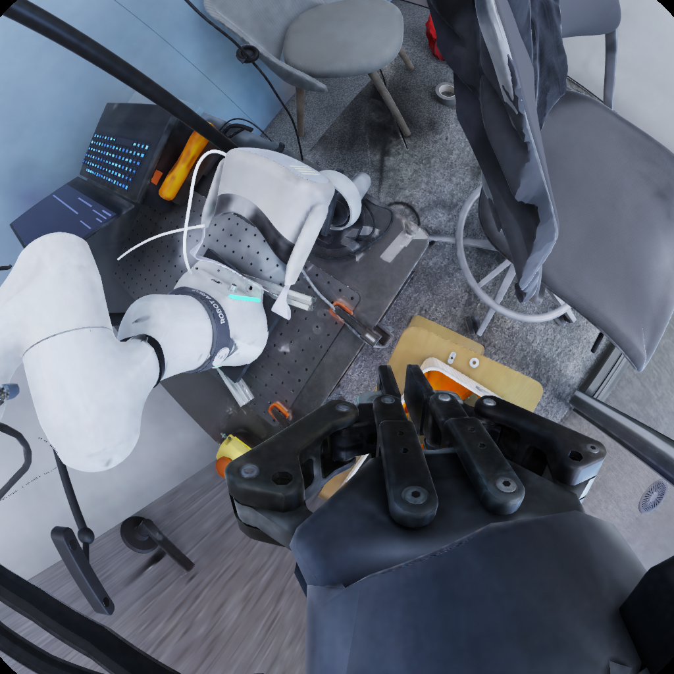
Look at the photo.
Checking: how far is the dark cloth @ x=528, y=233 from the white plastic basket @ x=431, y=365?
25.6 cm

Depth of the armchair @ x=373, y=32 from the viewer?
72.6 cm

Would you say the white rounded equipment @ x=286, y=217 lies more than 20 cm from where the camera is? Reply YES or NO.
YES

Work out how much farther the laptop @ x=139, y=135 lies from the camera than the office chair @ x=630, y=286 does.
8.9 cm

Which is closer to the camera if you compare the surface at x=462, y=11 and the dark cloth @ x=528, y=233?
The surface at x=462, y=11

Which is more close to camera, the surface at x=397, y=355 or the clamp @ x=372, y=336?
The clamp @ x=372, y=336

